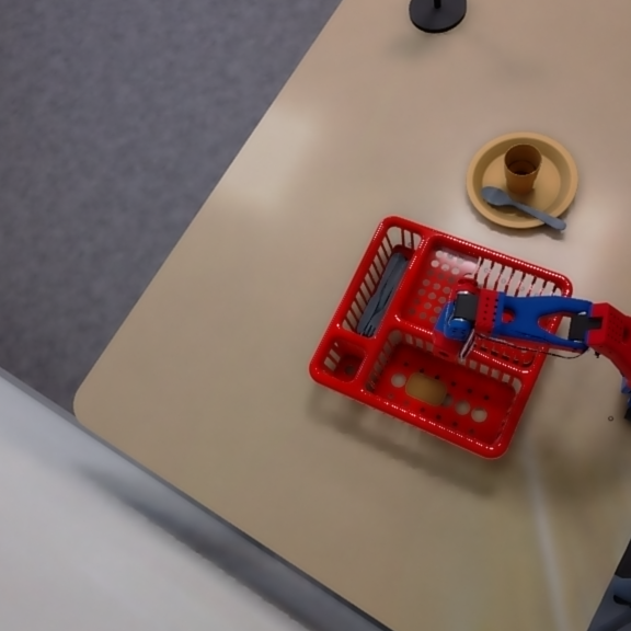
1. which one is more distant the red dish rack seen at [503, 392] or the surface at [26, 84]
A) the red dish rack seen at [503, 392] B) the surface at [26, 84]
B)
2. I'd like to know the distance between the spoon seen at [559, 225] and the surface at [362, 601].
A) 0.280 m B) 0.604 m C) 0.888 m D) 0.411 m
B)
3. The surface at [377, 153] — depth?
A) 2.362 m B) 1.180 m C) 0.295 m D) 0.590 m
B)
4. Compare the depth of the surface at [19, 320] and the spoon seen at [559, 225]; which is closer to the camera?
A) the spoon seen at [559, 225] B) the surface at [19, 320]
A)
